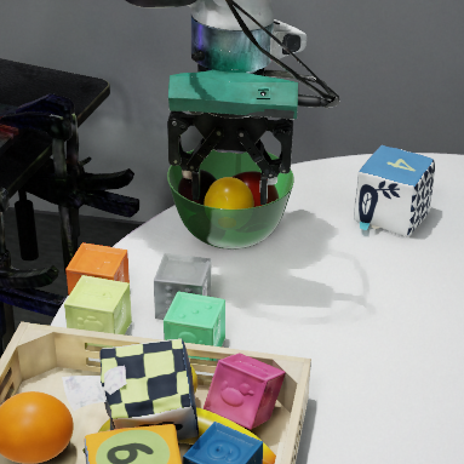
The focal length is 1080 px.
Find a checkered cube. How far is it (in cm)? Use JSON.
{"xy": [135, 373], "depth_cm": 97.8}
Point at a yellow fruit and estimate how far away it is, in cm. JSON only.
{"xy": [236, 189], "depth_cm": 127.2}
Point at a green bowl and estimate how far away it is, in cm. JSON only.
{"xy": [230, 223], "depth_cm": 127.7}
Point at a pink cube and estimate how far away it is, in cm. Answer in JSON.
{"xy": [248, 384], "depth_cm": 105.5}
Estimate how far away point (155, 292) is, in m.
1.20
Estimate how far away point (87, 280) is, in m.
1.18
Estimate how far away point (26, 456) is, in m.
0.99
